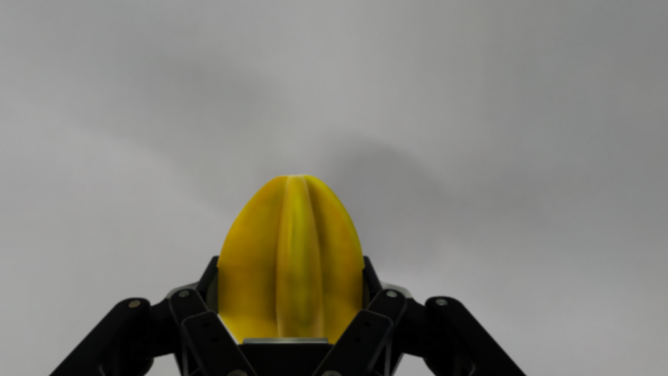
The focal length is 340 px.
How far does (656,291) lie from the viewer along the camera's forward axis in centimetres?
33.4

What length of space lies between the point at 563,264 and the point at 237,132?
297mm

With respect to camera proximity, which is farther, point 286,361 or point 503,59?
point 503,59

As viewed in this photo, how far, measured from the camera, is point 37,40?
0.23 m

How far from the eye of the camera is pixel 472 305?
321 mm

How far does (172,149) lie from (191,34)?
0.09 meters

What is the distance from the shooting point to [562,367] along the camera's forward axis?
343 mm

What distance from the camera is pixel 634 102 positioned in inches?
11.50

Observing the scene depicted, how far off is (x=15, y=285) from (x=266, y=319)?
266mm

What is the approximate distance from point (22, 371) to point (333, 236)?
0.34m

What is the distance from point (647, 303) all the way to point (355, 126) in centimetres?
29.8

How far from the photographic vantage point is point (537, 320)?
330 mm

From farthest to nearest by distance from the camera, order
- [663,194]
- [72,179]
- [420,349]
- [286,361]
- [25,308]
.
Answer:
[663,194]
[25,308]
[72,179]
[420,349]
[286,361]

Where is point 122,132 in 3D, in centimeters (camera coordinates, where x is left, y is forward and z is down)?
(17.2, 25.4, -4.5)

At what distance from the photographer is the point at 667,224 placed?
1.049 ft

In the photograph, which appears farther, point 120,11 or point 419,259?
point 419,259

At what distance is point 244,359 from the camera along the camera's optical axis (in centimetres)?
10.2

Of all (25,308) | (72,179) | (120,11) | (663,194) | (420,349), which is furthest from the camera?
(663,194)

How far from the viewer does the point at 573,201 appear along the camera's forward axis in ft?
1.01

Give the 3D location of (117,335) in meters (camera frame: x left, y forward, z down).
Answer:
(0.075, 0.114, 0.051)

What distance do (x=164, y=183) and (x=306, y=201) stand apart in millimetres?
165

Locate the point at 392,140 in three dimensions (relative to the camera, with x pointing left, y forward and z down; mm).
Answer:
(-45, 279, -40)
